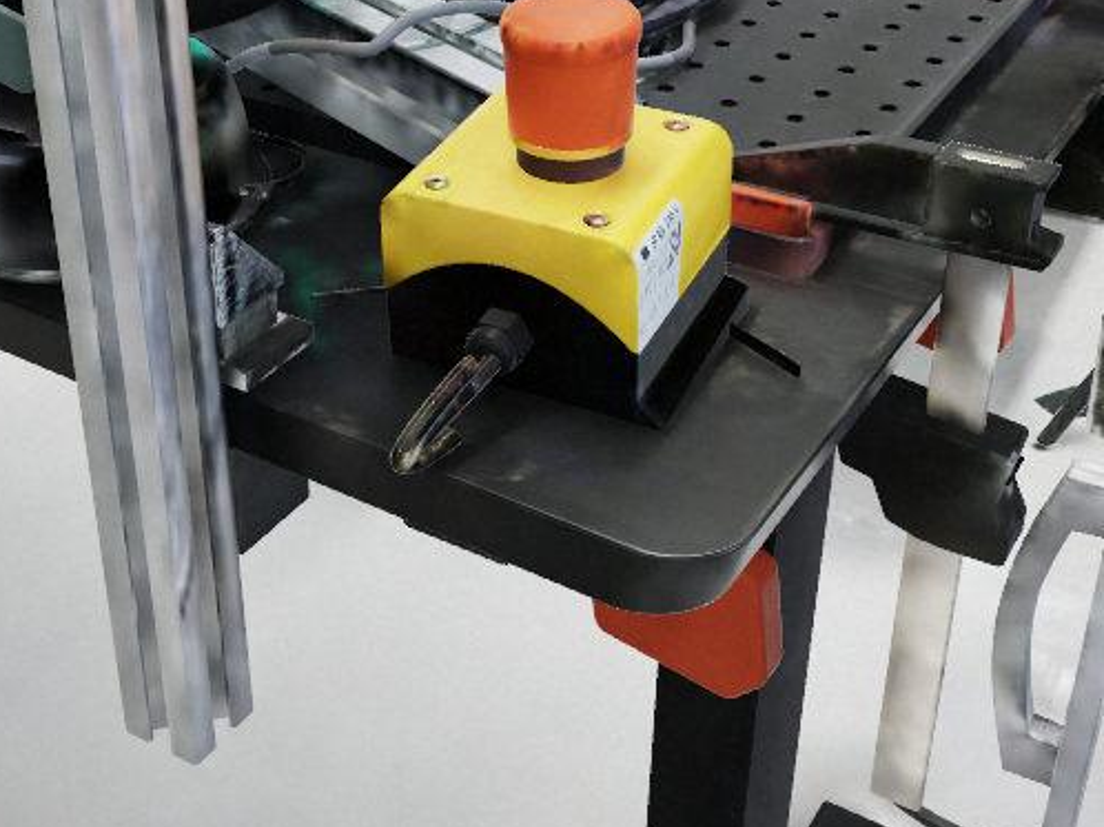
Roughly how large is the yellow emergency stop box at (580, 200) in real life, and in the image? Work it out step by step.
Physical span ≈ 11.0 cm
Edges: (525, 392), (636, 9)
Apparent span = √((636 − 525)² + (392 − 9)²) = 399 px
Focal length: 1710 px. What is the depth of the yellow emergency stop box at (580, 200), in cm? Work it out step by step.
Depth = focal length × physical span / apparent span = 1710 × 11.0 / 399 = 47.1 cm
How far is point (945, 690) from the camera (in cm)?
136.5
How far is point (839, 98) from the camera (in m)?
0.623
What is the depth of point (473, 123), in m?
0.496
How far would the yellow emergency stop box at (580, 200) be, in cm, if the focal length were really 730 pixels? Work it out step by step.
Depth = focal length × physical span / apparent span = 730 × 11.0 / 399 = 20.1 cm
